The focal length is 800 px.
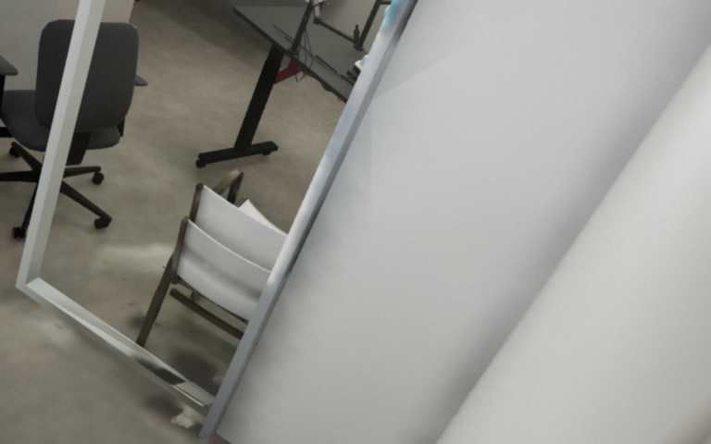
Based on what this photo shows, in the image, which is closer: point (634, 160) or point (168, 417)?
point (634, 160)

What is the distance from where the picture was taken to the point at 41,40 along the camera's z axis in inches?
127.39

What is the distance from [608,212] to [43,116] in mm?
2436

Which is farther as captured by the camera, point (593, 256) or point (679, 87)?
point (679, 87)

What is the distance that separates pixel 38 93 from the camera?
3.316 m

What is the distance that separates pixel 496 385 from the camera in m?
2.021

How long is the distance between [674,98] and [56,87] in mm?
2426

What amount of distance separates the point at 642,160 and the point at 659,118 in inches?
9.24

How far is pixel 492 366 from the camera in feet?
7.925

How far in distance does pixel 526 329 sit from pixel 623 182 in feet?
1.505

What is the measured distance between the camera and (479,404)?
2.150 metres

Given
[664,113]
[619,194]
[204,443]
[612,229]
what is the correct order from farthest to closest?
[204,443], [664,113], [619,194], [612,229]

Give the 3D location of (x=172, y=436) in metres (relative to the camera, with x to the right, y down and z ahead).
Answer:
(-0.714, 0.837, 3.142)

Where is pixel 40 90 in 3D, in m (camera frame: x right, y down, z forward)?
(-1.296, -0.542, 3.308)

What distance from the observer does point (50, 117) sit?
133.06 inches

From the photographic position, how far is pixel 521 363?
5.915ft

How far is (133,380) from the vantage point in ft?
10.773

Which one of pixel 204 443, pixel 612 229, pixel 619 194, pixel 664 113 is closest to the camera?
pixel 612 229

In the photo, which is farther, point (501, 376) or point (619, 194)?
point (501, 376)

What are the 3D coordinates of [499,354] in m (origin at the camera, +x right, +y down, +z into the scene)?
(0.438, 0.404, 2.446)

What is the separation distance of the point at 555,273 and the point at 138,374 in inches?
72.92

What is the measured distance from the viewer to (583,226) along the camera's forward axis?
2.308m

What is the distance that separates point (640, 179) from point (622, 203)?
0.074 metres
